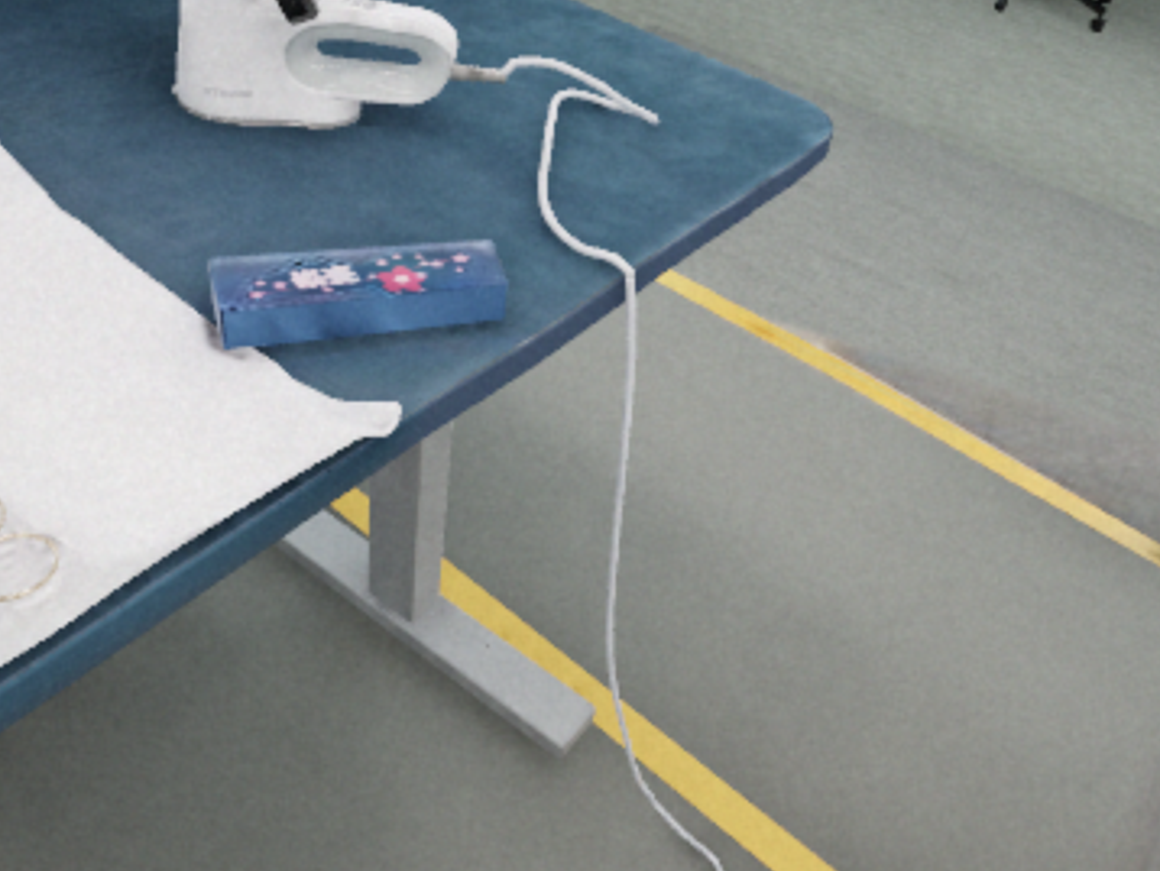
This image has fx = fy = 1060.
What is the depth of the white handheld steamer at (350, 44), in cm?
70.9
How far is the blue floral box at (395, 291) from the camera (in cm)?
56.1
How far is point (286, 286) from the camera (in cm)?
57.7
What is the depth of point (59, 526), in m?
0.46
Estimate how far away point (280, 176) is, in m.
0.71
